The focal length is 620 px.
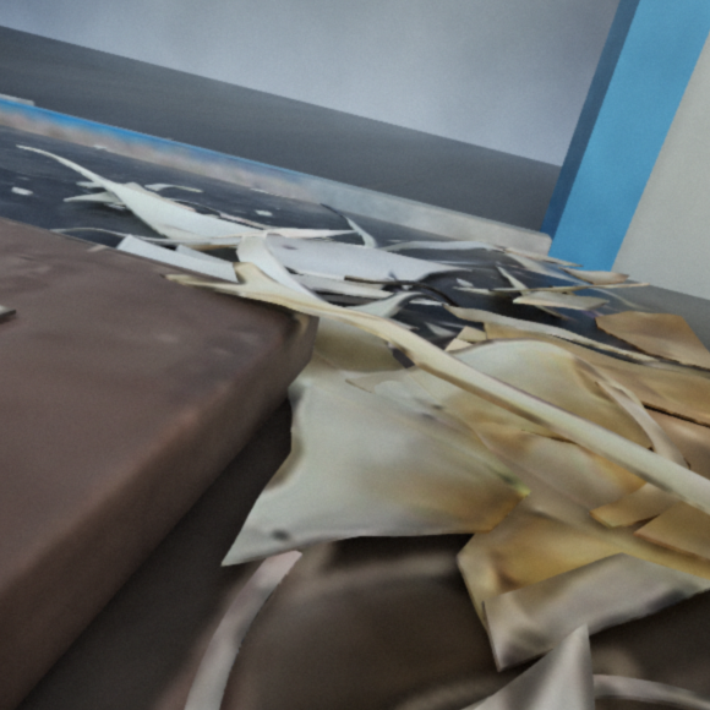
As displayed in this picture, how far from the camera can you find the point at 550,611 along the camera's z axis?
144mm

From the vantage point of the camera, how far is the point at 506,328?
1.124 ft

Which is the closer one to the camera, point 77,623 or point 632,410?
point 77,623

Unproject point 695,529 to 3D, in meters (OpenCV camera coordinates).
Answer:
(0.108, 0.056, 0.193)

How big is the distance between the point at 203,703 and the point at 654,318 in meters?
0.440

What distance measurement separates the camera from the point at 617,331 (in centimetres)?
41.6

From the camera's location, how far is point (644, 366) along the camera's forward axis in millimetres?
354

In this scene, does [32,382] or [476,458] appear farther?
[476,458]

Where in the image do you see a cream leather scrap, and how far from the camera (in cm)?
[347,468], 18.3 cm

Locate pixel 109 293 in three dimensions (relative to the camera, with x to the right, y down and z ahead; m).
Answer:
(-0.081, -0.019, 0.209)

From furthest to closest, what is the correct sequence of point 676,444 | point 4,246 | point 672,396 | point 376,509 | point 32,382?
point 672,396, point 676,444, point 4,246, point 376,509, point 32,382

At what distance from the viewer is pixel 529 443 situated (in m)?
0.230

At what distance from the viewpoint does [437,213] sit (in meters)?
0.609

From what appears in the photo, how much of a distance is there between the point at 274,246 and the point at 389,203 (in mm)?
256

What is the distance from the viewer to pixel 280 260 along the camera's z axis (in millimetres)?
364

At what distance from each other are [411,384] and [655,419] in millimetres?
113

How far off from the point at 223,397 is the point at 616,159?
51.7 cm

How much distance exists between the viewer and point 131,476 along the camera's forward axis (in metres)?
0.121
